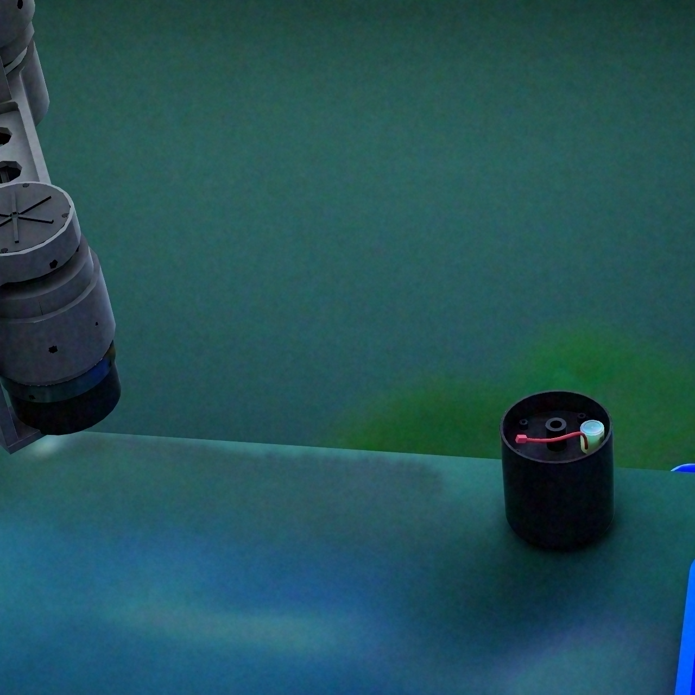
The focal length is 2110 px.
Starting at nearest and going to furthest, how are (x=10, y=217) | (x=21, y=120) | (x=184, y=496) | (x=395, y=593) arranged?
(x=10, y=217) → (x=21, y=120) → (x=395, y=593) → (x=184, y=496)

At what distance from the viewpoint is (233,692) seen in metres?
1.355

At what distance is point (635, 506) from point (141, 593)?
34.3cm

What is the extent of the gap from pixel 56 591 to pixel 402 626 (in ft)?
0.794

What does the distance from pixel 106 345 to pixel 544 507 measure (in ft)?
1.145

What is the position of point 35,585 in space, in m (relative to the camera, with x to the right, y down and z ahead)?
(-0.214, 0.163, 1.450)

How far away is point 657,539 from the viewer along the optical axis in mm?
1426

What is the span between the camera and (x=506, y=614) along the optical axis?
138.5 cm

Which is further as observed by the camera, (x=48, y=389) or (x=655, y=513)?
(x=655, y=513)

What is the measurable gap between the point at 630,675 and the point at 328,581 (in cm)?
21.8

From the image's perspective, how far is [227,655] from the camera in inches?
54.37

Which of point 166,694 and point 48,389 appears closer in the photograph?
point 48,389

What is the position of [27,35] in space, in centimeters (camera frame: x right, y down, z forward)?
(-20.4, -19.9, 134.8)

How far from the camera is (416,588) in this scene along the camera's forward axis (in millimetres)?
1412

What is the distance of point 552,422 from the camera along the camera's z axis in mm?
1406

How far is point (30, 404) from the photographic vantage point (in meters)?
1.217

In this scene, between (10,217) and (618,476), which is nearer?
(10,217)

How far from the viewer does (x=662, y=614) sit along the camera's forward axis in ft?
4.500

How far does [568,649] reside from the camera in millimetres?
1356

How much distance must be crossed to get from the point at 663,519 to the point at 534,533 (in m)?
0.092

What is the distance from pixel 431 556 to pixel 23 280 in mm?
408

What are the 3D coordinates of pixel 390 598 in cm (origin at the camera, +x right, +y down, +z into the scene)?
(2.9, 16.7, 140.7)

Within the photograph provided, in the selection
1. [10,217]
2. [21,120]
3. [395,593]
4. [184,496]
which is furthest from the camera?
[184,496]
